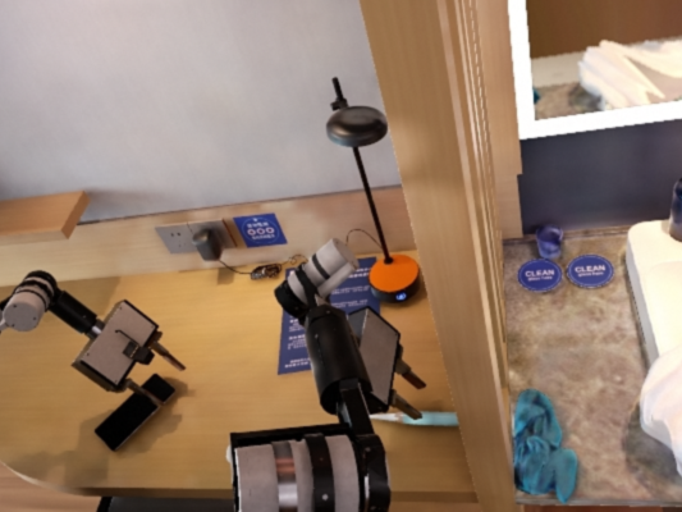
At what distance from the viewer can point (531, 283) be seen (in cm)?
128.0

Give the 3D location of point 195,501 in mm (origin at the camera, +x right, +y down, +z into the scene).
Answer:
(-336, 565, 1524)

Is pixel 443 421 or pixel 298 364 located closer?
pixel 443 421

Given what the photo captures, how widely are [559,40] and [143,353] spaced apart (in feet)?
2.86

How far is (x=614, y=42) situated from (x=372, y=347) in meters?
0.60

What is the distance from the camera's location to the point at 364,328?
1015 millimetres

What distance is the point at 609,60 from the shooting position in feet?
3.46

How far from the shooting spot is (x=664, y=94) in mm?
1082

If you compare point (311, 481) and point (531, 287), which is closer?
point (311, 481)

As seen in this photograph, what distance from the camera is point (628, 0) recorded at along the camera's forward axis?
3.217ft

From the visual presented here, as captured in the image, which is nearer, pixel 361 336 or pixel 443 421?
pixel 361 336

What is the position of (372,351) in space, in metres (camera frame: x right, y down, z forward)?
(0.049, 0.145, 1.012)

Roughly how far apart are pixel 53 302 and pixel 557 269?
0.93 m

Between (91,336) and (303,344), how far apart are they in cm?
39.9

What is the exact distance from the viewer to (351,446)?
64.9 centimetres

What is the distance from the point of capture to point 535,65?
1.08 m

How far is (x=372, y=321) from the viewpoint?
1037mm
